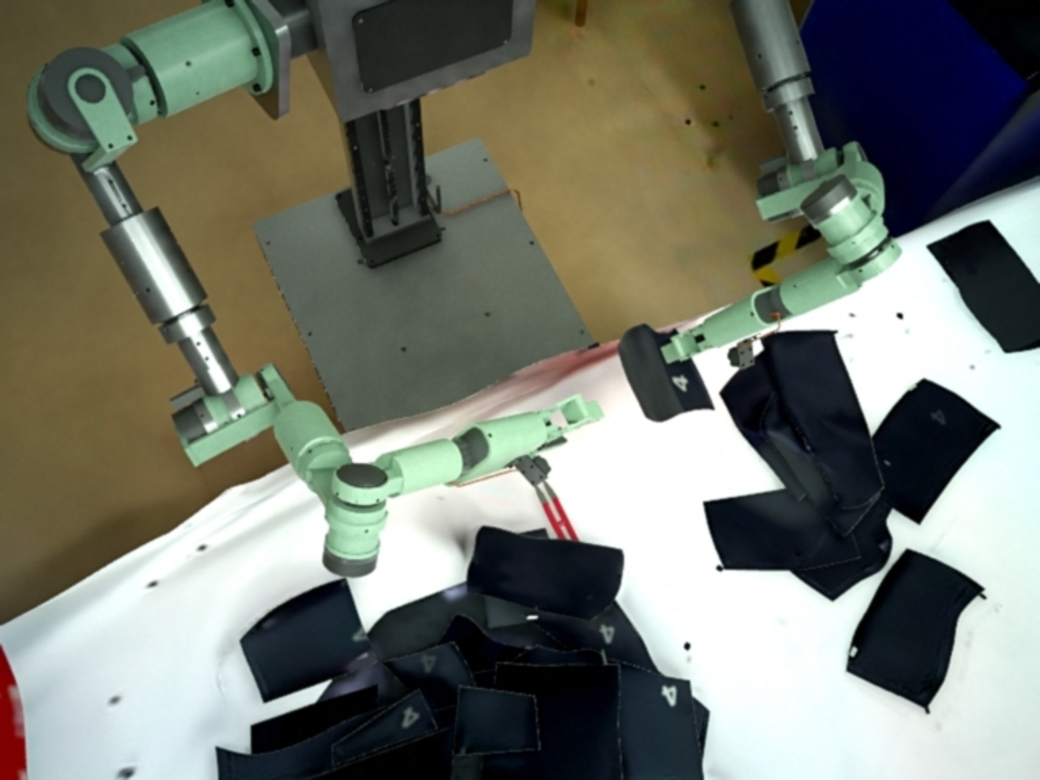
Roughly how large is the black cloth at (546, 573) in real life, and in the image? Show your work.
True size ≈ 22.0 cm
Endpoints: (471, 558), (619, 588)
Size in pixels = √((619 - 471)² + (588 - 558)²) = 151 px
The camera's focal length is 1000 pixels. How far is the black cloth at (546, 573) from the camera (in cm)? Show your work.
Distance from the camera = focal length · true size / size in pixels = 1000 · 22.0 / 151 = 145.7 cm
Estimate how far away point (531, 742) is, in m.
1.279
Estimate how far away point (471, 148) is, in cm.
219.8
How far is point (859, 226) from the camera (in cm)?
102.7
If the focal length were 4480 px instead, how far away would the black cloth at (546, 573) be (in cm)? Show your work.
Distance from the camera = focal length · true size / size in pixels = 4480 · 22.0 / 151 = 652.7 cm
